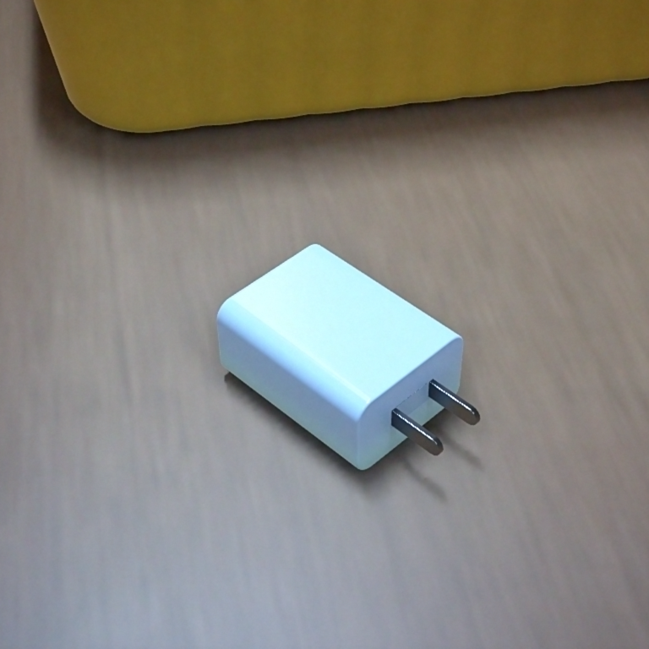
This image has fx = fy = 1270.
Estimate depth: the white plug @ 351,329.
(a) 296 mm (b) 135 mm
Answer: a
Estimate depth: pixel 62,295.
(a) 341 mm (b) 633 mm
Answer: a
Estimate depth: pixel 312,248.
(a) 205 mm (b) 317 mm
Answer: b
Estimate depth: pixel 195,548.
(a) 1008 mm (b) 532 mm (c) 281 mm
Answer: c
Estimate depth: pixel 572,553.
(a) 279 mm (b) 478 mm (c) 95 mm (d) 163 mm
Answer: a
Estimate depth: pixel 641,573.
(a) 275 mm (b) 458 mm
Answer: a
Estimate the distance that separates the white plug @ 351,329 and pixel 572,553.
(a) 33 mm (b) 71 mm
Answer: b
